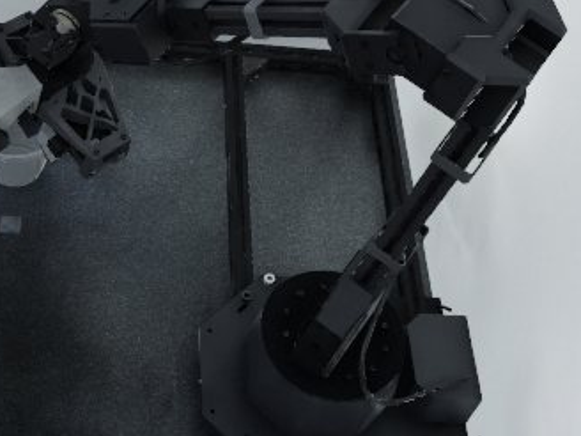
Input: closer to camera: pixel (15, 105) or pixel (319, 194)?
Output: That's pixel (15, 105).
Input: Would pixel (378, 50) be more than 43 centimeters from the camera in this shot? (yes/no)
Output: yes
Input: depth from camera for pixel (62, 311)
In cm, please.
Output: 100.1 centimeters.
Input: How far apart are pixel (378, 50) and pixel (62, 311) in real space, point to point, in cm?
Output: Around 48.6 centimeters, point to point.
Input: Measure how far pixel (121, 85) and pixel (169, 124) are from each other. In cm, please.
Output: Approximately 7.3 centimeters.
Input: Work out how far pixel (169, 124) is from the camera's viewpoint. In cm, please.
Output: Maybe 115.8 centimeters.
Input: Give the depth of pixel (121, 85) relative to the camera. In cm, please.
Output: It's 117.8 centimeters away.
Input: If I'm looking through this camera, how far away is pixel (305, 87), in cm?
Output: About 122.8 centimeters from the camera.
